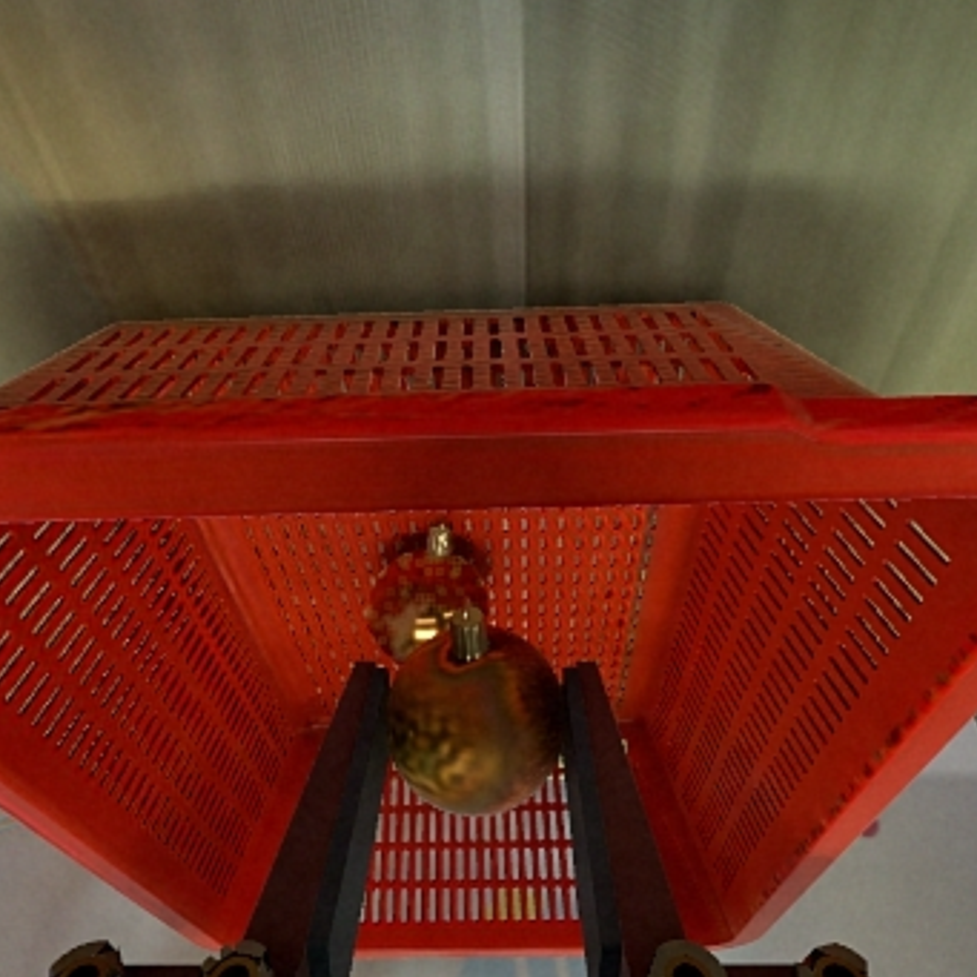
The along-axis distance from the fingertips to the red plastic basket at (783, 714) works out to 69 mm.
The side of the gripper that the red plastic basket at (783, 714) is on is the right.
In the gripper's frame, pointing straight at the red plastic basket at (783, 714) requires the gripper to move down.
